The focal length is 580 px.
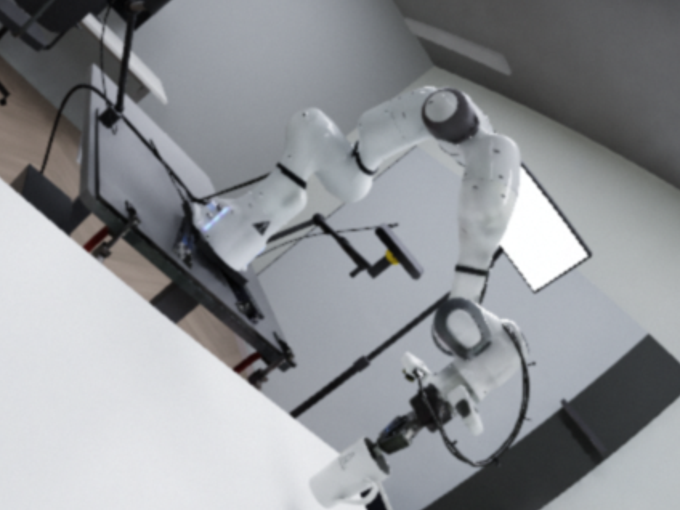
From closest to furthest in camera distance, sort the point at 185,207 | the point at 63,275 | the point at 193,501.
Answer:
the point at 193,501
the point at 63,275
the point at 185,207

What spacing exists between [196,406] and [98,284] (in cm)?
26.4

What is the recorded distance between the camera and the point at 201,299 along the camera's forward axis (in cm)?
120.5

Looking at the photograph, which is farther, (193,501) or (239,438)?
(239,438)

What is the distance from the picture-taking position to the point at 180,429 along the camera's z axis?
82.3 cm

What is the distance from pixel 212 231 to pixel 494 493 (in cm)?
172.2

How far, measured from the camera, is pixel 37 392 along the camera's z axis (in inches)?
23.02

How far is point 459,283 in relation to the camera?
44.20 inches

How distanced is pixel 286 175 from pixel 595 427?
5.736 ft

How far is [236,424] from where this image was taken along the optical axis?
3.334 ft

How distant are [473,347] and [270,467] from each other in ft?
1.388

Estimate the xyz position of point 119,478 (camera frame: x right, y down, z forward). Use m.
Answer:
(-0.252, 0.259, 0.607)

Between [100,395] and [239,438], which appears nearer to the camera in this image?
[100,395]

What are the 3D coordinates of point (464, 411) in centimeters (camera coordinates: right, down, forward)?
(21.2, 25.7, 94.3)

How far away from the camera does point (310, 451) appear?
4.124ft

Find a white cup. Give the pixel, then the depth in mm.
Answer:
(340, 478), 941 mm

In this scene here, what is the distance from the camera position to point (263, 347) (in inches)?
52.61

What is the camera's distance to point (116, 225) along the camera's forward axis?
1.049 metres
